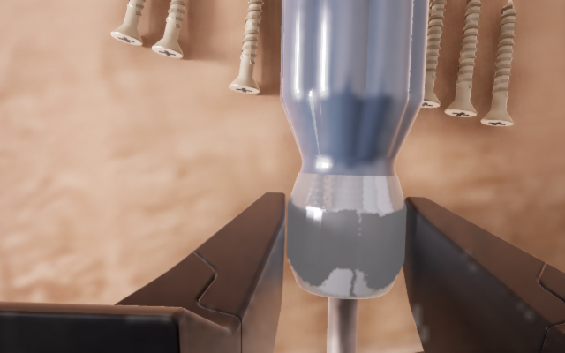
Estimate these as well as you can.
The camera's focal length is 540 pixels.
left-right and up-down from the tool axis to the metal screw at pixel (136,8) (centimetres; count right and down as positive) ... [-4.3, -3.8]
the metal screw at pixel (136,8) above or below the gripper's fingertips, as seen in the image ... above
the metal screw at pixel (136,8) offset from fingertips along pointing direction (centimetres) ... 2.8
